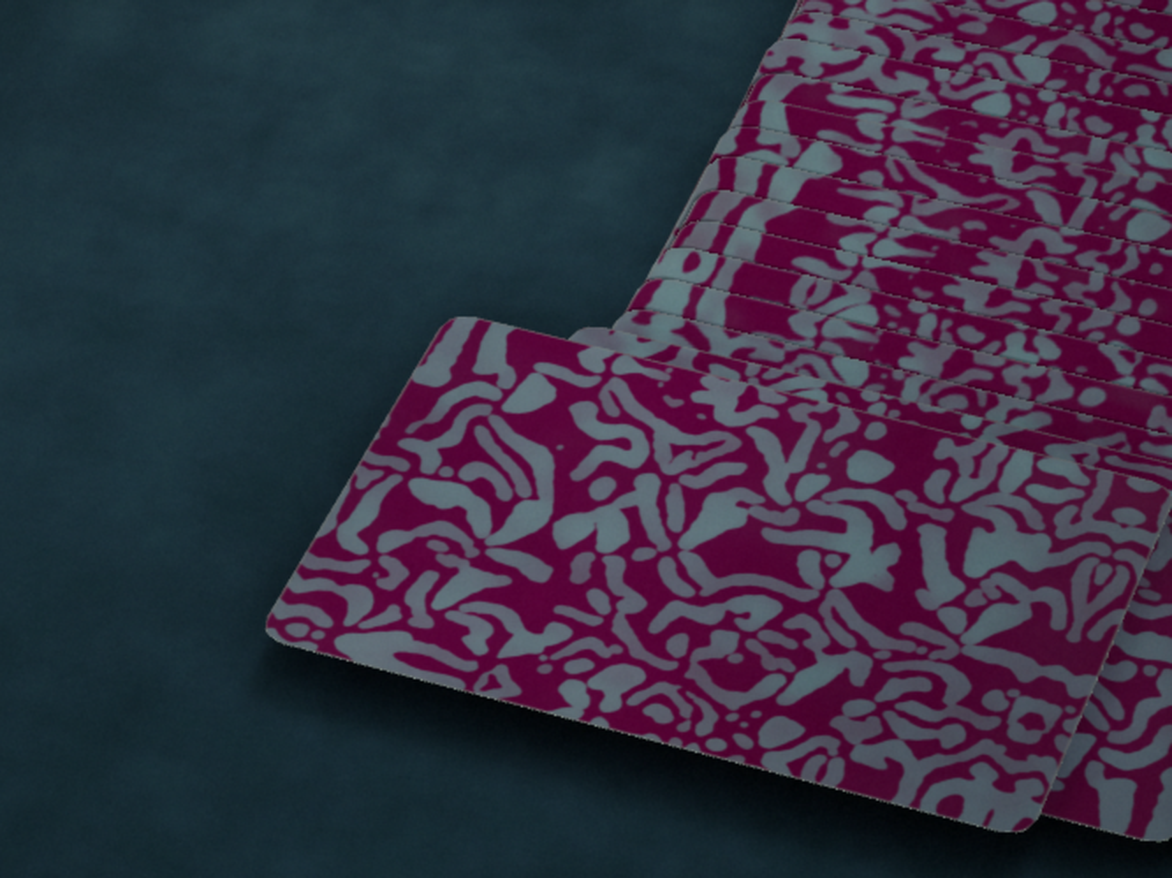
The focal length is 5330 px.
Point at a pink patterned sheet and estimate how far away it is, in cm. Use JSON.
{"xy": [817, 595], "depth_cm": 58.4}
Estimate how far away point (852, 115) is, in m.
0.654
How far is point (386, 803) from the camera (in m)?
0.571
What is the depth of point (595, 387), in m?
0.609
